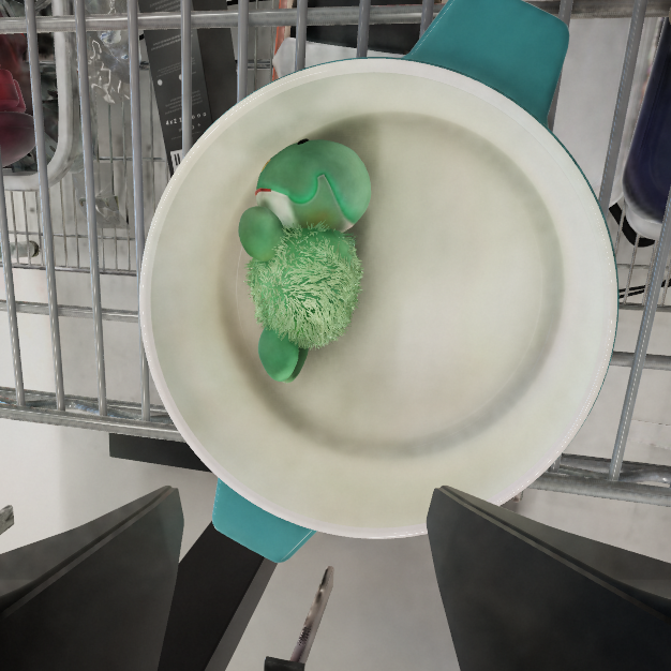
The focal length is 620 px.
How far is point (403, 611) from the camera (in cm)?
106.1
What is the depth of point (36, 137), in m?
0.23
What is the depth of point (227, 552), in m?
0.66
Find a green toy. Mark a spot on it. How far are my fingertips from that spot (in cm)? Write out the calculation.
Where the fingertips would meet: at (305, 502), depth ≈ 12.3 cm
Green toy: at (310, 184), depth ≈ 17.7 cm
Ahead = object depth - fingertip depth = 17.7 - 12.3 = 5.4 cm
Right of the fingertips ≈ 0.3 cm
Down from the fingertips ≈ -8.3 cm
Straight-line distance = √(ahead² + right² + down²) = √(5.4² + 0.3² + (-8.3)²) = 9.9 cm
